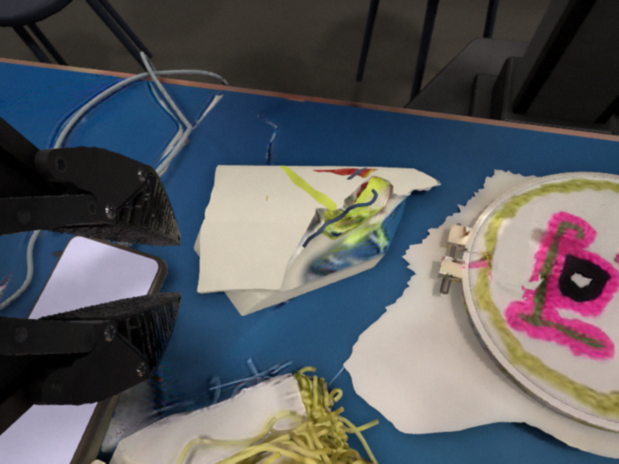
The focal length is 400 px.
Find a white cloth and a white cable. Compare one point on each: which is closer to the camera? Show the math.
White cloth: at (253, 420), depth: about 21.6 cm
White cable: at (116, 85), depth: about 34.9 cm
Compare the depths: 21.6 < 34.9
Closer: white cloth
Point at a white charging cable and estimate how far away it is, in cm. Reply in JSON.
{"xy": [162, 167], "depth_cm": 28.0}
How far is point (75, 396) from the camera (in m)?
0.108
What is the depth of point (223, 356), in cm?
26.2
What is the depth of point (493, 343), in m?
0.225
